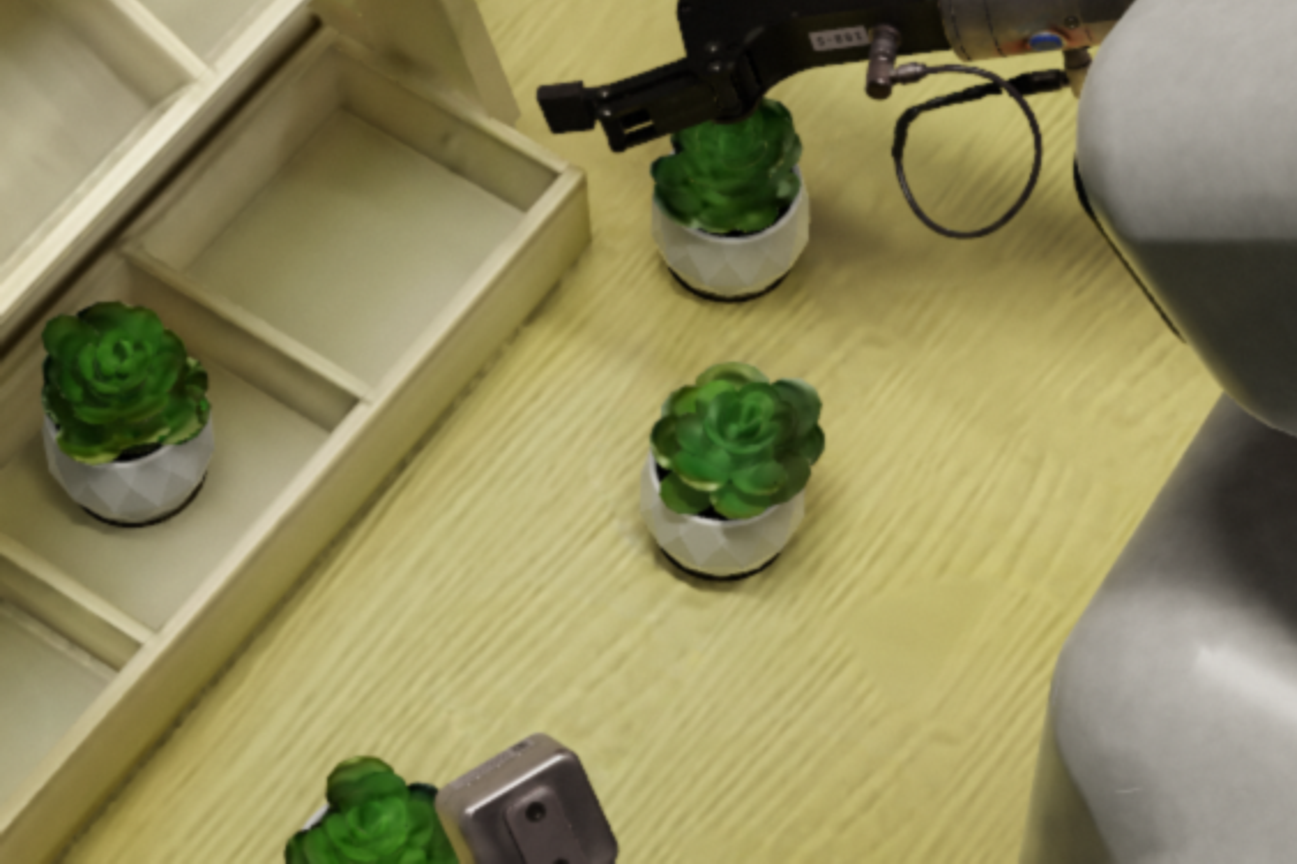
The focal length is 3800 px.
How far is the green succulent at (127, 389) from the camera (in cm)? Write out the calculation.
True size ≈ 8.8 cm
Edge pixels: (127, 304), (127, 527)
Size in the image = 527 - 304 = 223 px
Depth = focal length × true size / size in the image = 3800 × 8.8 / 223 = 150.0 cm
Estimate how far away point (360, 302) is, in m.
1.53
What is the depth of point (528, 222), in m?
1.50
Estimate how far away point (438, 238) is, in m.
1.55
